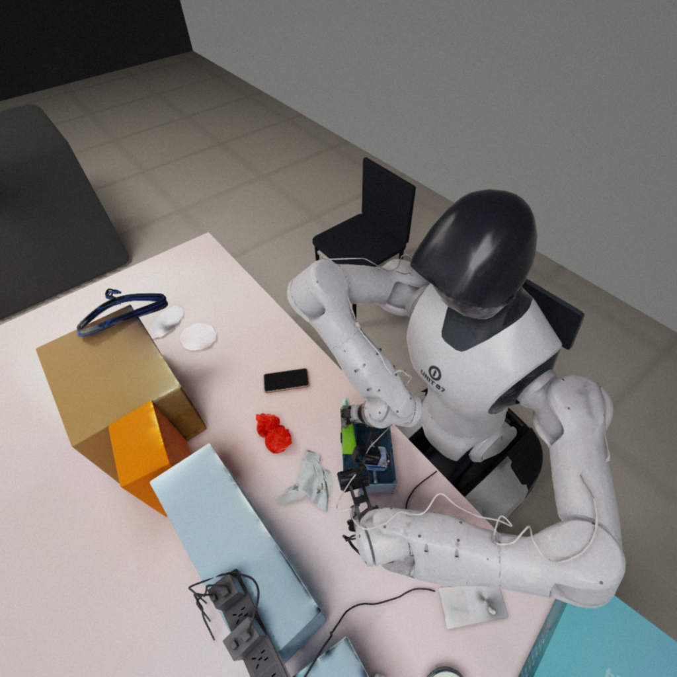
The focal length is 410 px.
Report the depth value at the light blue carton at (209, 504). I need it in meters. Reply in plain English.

About 0.951 m from the camera.

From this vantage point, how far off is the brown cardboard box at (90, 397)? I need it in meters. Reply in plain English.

Roughly 1.136 m.

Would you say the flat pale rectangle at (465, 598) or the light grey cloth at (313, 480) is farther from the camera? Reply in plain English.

The light grey cloth, it's more distant.

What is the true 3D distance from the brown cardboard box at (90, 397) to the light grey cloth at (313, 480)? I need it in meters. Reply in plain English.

Approximately 0.672 m.

